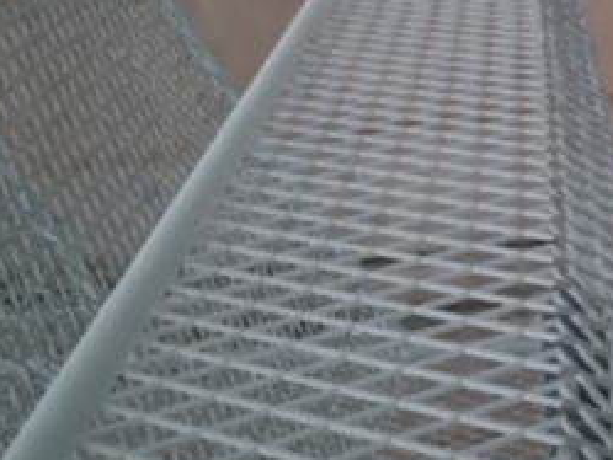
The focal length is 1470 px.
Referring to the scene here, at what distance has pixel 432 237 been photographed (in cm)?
13.9

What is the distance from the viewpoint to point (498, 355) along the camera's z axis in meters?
0.113

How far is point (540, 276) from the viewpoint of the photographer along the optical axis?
12.8 centimetres

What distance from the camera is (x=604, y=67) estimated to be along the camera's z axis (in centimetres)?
43.6

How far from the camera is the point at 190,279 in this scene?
5.33 inches

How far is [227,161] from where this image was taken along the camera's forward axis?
0.165 metres

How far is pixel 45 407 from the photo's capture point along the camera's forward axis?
0.110 m
